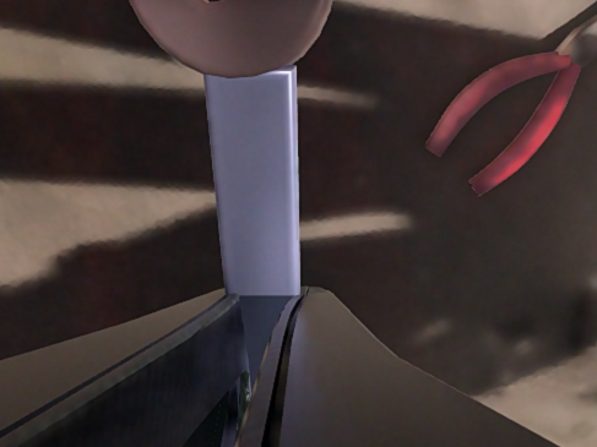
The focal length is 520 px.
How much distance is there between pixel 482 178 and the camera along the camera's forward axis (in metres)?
0.284

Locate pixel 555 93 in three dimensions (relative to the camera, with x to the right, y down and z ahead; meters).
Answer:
(0.134, -0.068, 0.263)

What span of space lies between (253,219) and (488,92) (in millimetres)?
236

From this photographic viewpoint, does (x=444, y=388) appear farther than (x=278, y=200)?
No

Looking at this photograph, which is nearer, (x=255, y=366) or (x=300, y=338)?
(x=300, y=338)

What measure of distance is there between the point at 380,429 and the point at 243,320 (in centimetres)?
4.4

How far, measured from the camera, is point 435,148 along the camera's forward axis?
27.7 cm

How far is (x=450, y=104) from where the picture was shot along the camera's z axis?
0.272 metres

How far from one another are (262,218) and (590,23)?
0.853ft

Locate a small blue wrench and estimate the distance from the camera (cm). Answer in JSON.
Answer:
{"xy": [258, 108], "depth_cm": 5.7}

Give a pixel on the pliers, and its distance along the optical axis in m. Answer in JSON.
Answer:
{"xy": [593, 33], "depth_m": 0.250}

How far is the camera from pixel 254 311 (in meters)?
0.067

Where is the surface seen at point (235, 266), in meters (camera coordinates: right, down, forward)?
(-0.008, 0.005, 0.064)

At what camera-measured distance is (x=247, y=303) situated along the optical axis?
0.217 ft

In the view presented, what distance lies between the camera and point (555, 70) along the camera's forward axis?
259mm

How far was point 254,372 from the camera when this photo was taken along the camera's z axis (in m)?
0.070

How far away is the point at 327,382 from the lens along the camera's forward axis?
3.1 cm

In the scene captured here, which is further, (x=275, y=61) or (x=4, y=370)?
(x=275, y=61)
